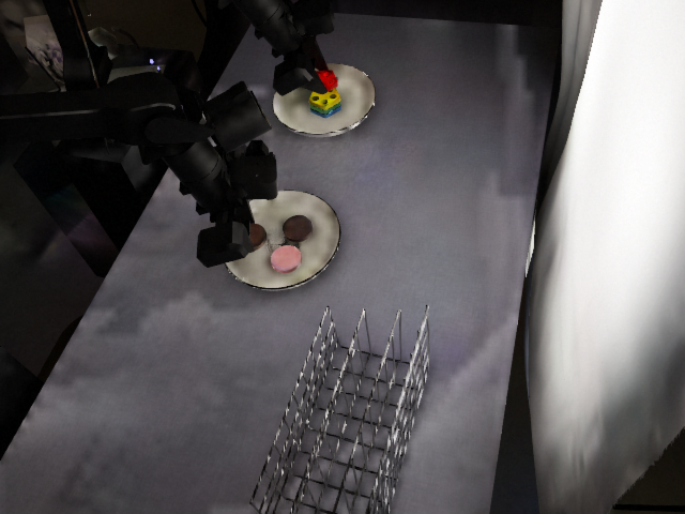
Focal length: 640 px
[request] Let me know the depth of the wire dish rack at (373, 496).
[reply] roughly 581mm
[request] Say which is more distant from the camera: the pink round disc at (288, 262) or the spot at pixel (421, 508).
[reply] the pink round disc at (288, 262)
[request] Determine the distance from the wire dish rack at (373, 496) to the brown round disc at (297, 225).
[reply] roughly 466mm
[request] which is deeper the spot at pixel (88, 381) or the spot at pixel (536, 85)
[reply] the spot at pixel (536, 85)
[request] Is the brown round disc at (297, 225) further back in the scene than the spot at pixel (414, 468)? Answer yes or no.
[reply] yes
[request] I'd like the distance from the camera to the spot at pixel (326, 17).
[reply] roughly 942mm
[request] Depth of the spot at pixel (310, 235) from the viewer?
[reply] roughly 947mm
